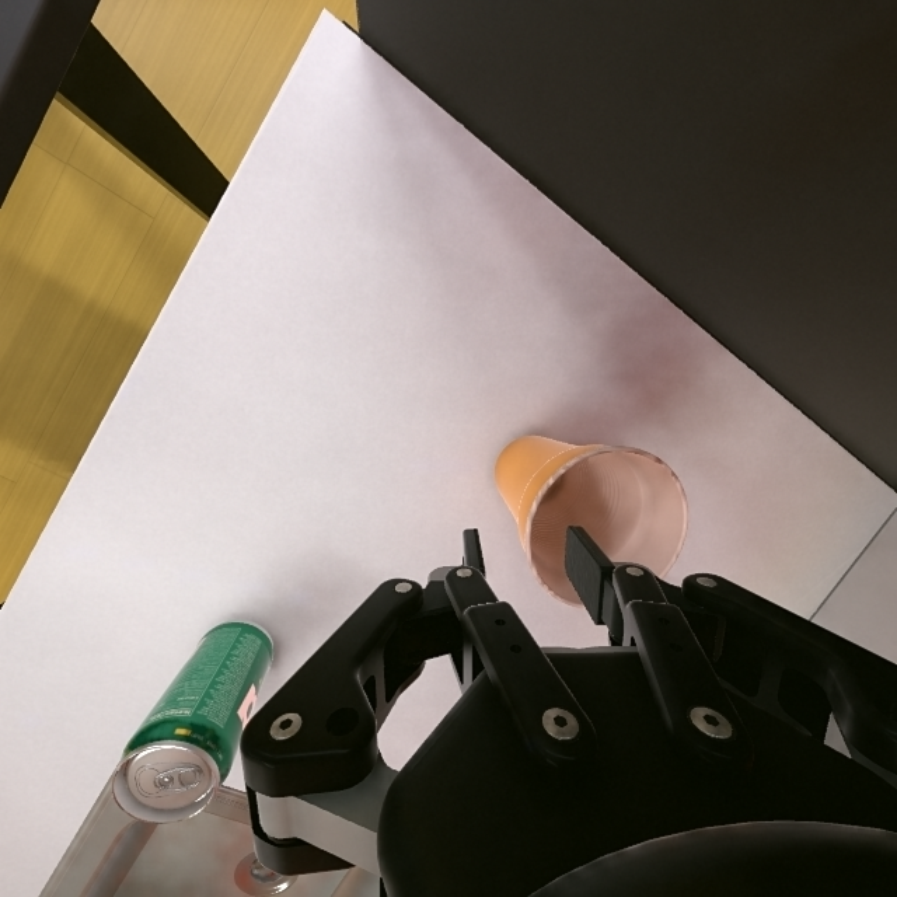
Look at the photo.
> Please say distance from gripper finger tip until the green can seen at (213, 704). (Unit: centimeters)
Around 20.4 centimeters.
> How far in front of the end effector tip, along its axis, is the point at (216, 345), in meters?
Around 0.111 meters.
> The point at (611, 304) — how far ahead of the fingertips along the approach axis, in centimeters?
Around 15.1 centimeters.
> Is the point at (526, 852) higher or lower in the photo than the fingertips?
Lower.
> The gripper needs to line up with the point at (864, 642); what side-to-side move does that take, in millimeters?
Right: 334 millimeters.
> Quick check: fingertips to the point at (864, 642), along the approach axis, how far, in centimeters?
Around 14.4 centimeters.
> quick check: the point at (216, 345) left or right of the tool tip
Left.
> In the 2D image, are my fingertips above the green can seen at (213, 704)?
Yes.
